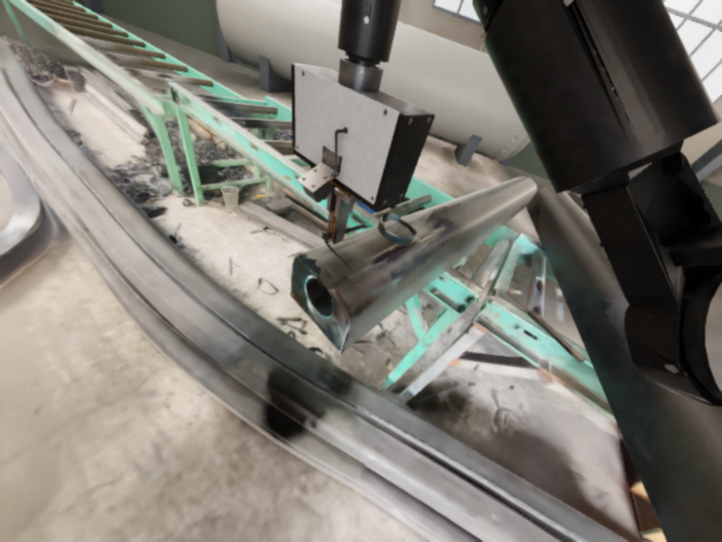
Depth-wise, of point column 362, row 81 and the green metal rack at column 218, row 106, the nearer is point column 362, row 81.
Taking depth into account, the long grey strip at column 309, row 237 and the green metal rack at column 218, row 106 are 36.5 inches apart.
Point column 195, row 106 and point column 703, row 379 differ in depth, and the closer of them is point column 703, row 379.
